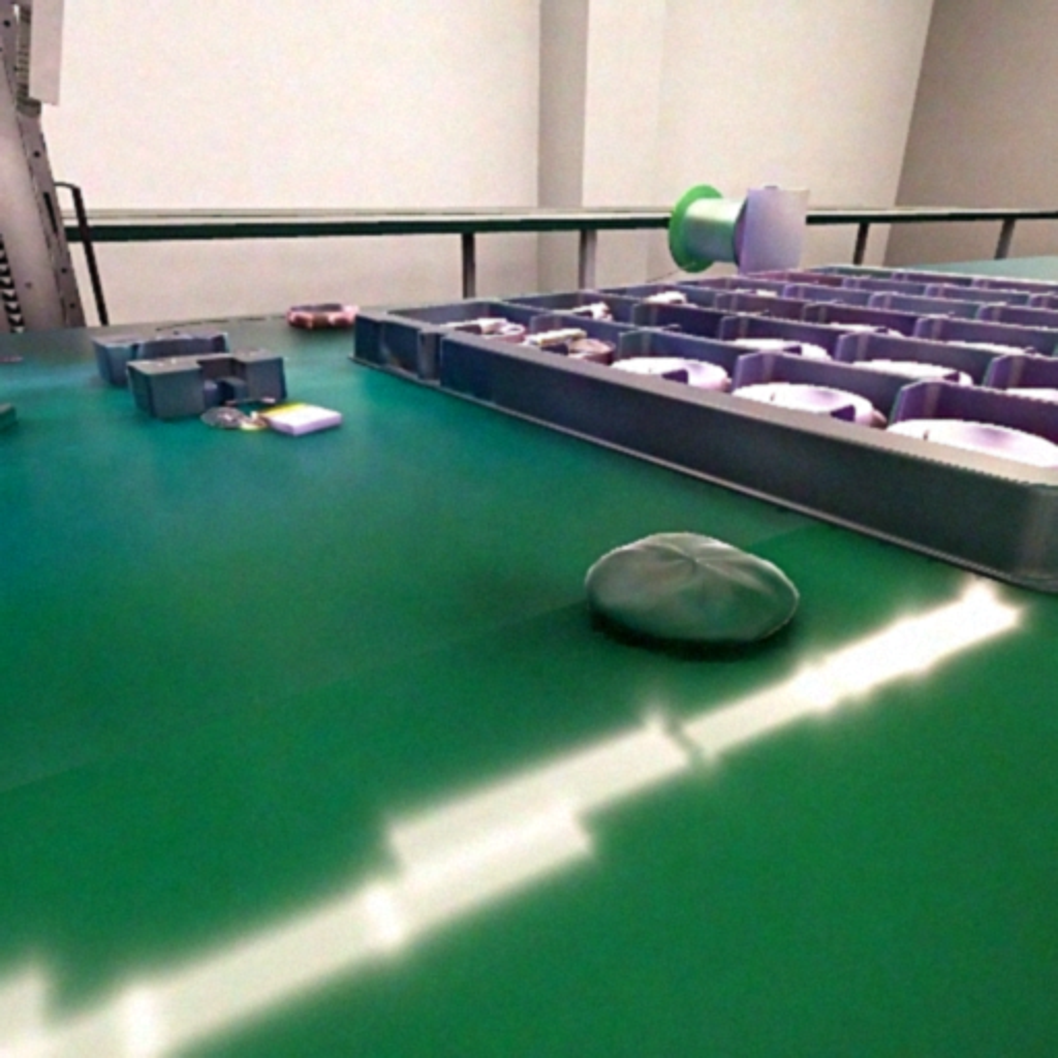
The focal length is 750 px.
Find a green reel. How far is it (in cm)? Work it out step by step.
Pixel: (730, 236)
Edge pixels: (669, 229), (803, 229)
Span in pixels = 803 - 669 = 134 px
True span ≈ 10.4 cm
Distance = focal length × true span / span in pixels = 750 × 10.4 / 134 = 58.2 cm
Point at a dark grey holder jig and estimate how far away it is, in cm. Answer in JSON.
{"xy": [205, 372], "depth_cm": 28.8}
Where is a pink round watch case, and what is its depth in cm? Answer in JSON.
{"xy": [294, 317], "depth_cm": 43.8}
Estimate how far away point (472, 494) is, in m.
0.207
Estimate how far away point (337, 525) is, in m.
0.188
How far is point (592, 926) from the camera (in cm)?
8.6
